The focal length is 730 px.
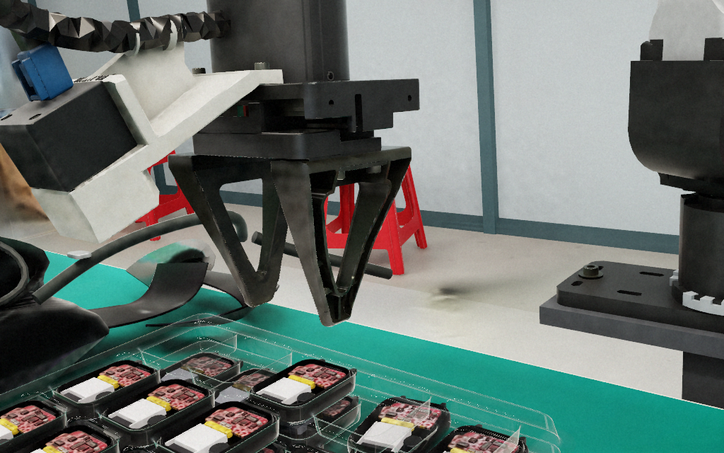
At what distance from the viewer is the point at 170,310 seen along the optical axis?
0.499 meters

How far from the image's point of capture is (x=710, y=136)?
363 millimetres

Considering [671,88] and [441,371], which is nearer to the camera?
[671,88]

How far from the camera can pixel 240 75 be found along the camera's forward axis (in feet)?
0.860

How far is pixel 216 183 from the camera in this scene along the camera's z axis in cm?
31.6

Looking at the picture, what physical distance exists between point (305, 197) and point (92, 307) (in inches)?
14.84

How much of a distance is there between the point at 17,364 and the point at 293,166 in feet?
0.751

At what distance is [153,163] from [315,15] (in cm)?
8.7

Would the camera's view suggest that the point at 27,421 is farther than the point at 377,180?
Yes

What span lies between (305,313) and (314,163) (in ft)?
0.916

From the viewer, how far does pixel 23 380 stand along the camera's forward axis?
40.7cm

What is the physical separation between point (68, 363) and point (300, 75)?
263 mm

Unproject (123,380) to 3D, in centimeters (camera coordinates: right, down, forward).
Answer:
(-12.3, 7.9, 37.6)

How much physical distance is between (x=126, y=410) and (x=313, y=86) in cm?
18.8

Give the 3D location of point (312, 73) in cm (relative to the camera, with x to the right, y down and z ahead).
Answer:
(-1.9, -5.9, 28.2)

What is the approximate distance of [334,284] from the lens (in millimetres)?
297

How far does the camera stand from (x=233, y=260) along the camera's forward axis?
1.068 ft

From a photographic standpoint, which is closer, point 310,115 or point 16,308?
point 310,115

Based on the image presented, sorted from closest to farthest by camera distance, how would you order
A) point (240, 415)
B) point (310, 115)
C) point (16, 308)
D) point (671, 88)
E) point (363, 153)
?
point (310, 115) → point (363, 153) → point (240, 415) → point (671, 88) → point (16, 308)

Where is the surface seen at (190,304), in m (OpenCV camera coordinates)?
(-0.134, 0.061, 0.569)

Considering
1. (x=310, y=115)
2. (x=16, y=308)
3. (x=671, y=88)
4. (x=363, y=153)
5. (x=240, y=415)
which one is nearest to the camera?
(x=310, y=115)

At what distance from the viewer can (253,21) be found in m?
0.275

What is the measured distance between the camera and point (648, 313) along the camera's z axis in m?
0.430
